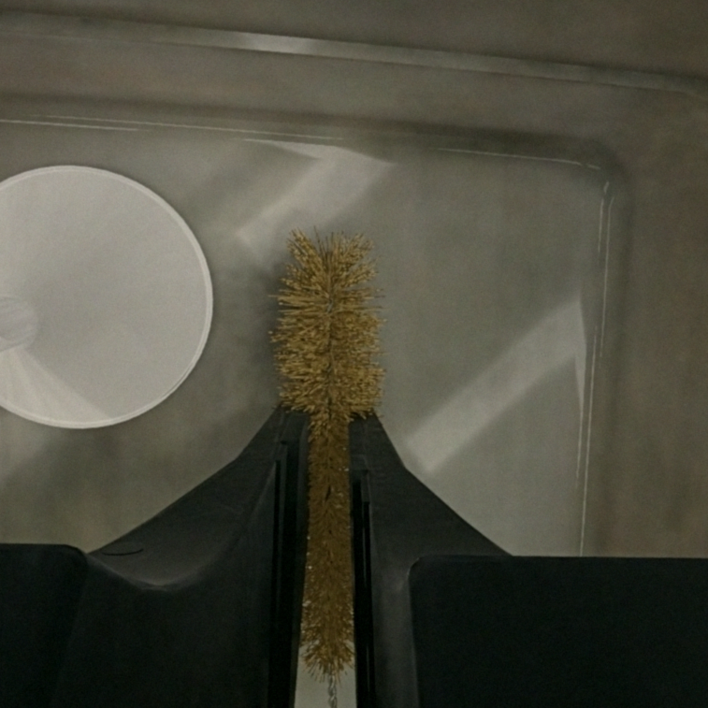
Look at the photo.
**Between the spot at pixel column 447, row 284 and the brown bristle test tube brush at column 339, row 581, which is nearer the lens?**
brown bristle test tube brush at column 339, row 581

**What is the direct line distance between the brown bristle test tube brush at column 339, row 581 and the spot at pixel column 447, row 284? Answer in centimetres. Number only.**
7.3

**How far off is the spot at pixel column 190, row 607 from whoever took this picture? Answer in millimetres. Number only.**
59

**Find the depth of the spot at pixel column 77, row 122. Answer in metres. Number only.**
0.154

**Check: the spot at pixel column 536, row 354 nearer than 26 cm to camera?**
yes

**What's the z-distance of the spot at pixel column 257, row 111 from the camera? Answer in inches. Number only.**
6.1

